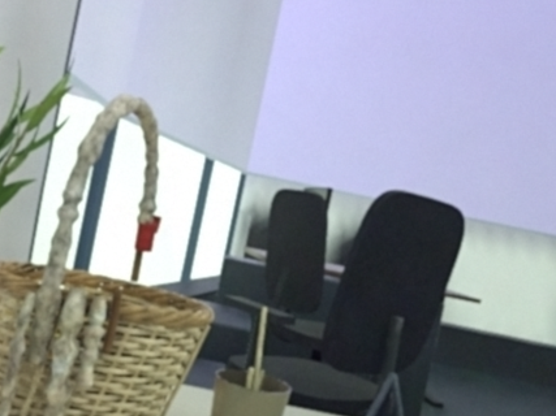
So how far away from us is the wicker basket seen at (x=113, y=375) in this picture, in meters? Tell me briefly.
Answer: 0.480m.
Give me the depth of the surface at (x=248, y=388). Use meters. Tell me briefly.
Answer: Depth: 0.456m.
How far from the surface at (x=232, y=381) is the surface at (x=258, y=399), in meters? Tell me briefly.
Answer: Close to 0.050m.
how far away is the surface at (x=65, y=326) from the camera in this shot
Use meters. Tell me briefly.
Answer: Depth: 0.437m.
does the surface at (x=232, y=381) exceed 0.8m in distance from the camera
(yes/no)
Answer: no
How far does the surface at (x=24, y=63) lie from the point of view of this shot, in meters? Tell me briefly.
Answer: Roughly 0.571m.
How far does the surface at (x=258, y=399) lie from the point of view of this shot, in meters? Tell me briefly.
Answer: Depth: 0.455m.
